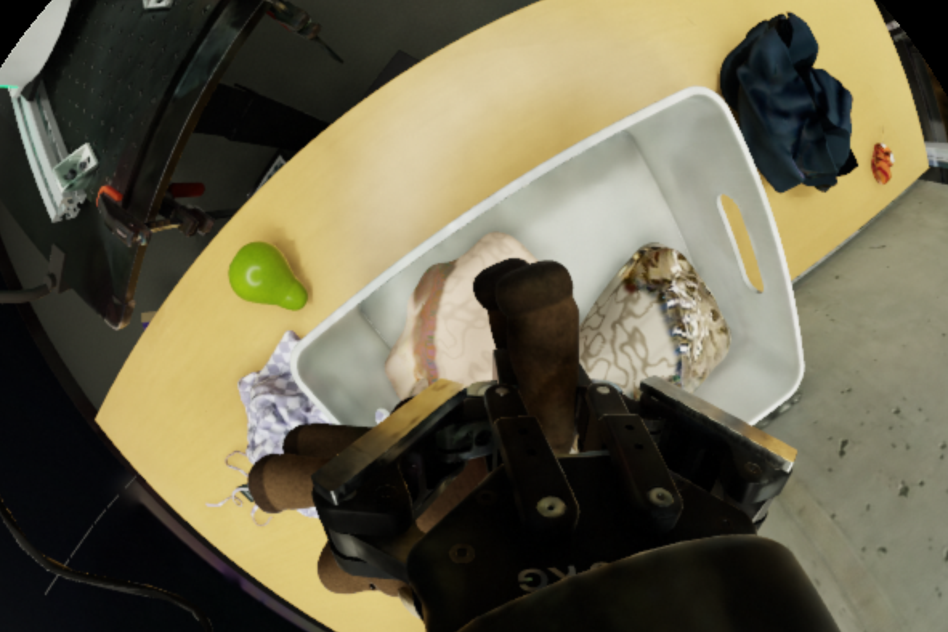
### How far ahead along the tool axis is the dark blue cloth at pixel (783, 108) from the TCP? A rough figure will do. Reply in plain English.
15 cm.

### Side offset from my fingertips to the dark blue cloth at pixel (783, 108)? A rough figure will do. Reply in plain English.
Roughly 29 cm right.

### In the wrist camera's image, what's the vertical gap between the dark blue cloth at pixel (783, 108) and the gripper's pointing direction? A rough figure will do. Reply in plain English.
That's 21 cm up, gripper frame.

